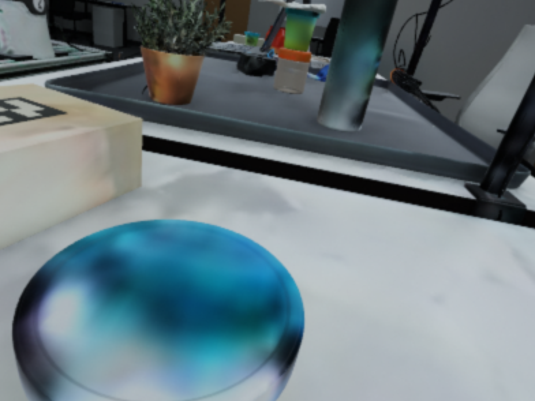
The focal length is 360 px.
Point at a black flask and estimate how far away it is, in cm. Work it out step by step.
Pixel: (356, 47)
Edges: (337, 29), (386, 41)
Size in pixels = √((386 − 337)² + (41 − 29)²) = 50 px
Real size ≈ 7.0 cm
Distance from the camera = focal length × real size / size in pixels = 360 × 7.0 / 50 = 50.4 cm
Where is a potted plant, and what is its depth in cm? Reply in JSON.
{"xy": [171, 53], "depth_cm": 48.9}
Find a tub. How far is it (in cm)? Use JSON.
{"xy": [302, 27], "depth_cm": 72.7}
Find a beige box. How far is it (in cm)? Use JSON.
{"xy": [55, 158], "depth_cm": 22.5}
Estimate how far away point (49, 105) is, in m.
0.278
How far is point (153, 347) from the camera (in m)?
0.079
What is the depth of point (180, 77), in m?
0.512
